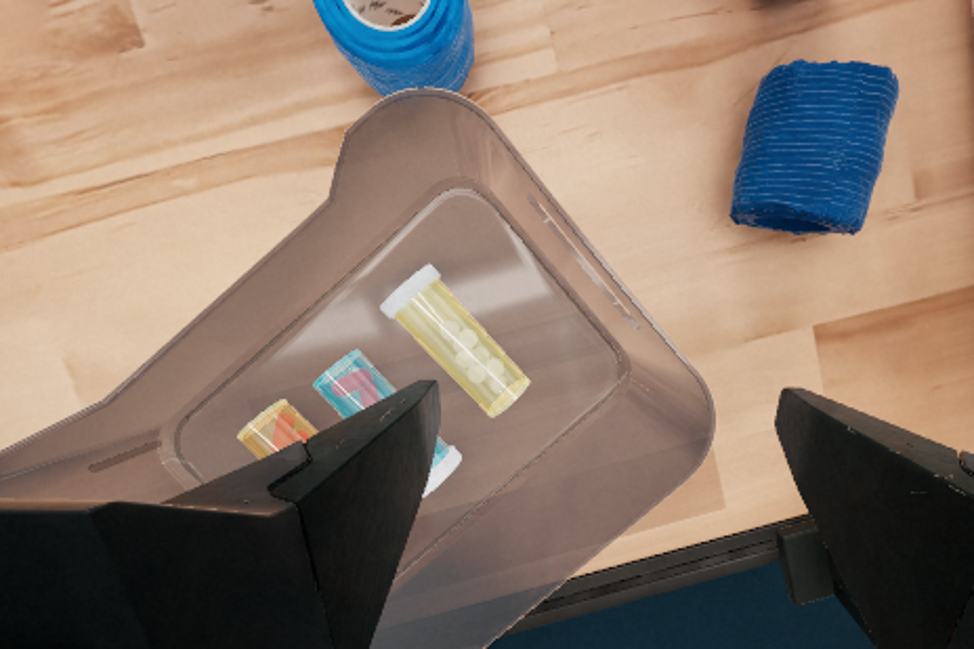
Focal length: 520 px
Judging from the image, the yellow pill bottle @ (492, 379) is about six centimetres long.
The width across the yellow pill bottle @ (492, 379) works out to two centimetres.
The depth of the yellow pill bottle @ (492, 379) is twenty centimetres.
